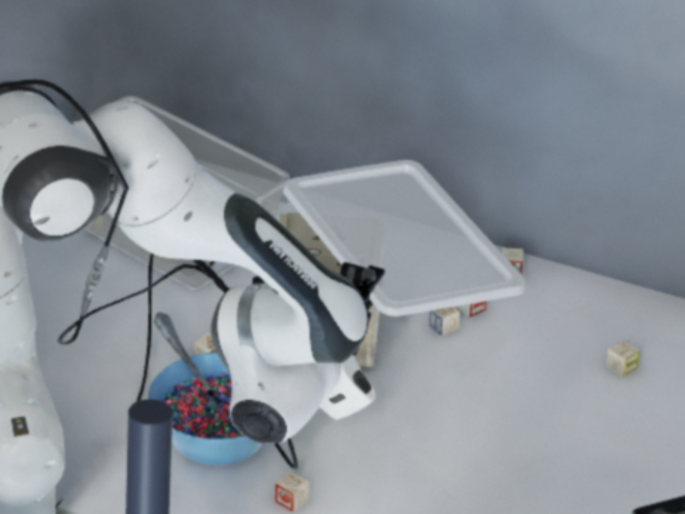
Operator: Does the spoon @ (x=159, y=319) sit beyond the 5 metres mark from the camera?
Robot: No.
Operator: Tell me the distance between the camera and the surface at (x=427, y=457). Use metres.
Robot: Depth: 3.15 metres.
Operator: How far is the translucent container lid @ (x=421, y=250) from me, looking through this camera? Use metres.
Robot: Looks like 3.20 metres.
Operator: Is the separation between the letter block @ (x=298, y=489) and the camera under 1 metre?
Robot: No.
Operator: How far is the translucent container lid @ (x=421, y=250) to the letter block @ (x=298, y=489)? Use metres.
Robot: Approximately 0.37 metres.
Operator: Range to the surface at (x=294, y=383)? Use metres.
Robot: Somewhere near 2.86 metres.
